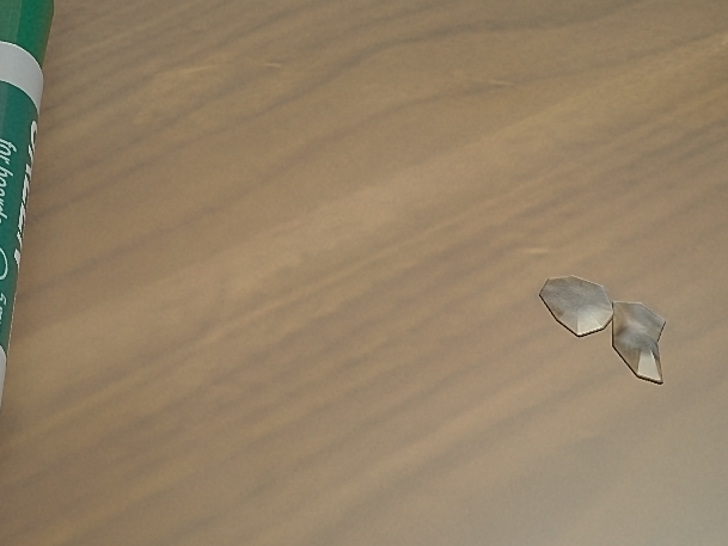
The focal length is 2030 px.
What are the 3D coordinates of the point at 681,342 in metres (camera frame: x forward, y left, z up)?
(0.374, -0.059, -0.013)

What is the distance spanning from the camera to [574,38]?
17.32 inches

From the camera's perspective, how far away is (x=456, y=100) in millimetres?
420

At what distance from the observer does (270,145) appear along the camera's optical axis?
0.403 meters

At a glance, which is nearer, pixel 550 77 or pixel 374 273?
pixel 374 273

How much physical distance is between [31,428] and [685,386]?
0.382 ft

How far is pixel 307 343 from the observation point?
14.32 inches

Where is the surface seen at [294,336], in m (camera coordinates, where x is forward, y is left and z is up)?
(0.365, 0.012, -0.011)

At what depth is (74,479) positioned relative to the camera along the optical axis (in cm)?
33.5

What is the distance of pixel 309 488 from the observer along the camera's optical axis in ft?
1.113

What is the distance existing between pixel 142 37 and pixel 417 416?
11.6 cm

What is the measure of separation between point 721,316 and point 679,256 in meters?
0.017

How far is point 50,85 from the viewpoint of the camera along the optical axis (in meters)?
0.409

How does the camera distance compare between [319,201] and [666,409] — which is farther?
[319,201]

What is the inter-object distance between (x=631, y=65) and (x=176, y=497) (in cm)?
15.7

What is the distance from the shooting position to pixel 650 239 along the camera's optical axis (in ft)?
1.293
